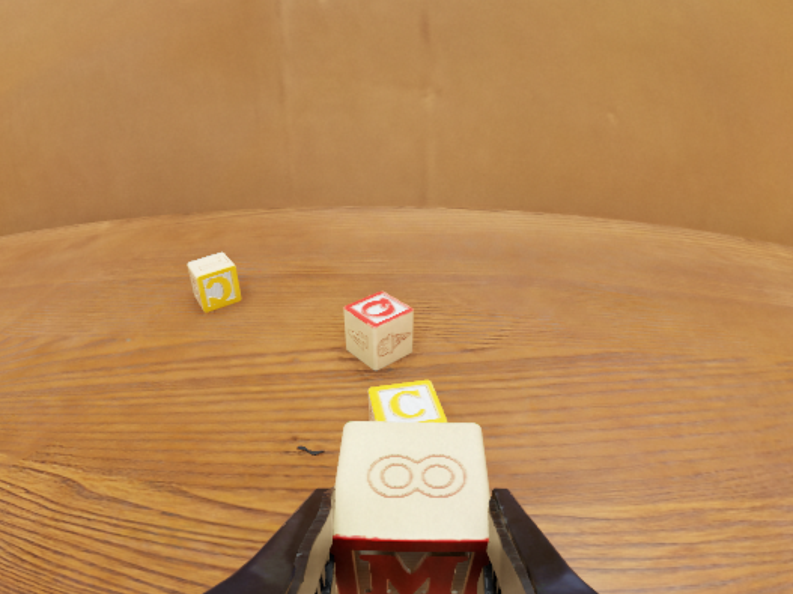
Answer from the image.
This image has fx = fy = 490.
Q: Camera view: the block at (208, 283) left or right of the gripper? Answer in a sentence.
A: For alignment with the block at (208, 283), the direction of travel is left.
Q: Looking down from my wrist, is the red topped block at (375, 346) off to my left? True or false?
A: True
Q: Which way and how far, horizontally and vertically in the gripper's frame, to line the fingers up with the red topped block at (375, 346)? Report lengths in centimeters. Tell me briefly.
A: Move 2.0 cm left and 4.2 cm down.
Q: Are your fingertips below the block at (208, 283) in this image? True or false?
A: True.
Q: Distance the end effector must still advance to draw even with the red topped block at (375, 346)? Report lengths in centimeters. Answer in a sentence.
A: Moving straight along its axis, the tool tip reaches the level of the red topped block at (375, 346) after 16.7 cm.
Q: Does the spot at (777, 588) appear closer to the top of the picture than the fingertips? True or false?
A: False.
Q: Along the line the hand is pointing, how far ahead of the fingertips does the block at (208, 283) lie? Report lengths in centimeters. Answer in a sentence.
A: The axial distance from the jaws to the block at (208, 283) is 22.9 cm.
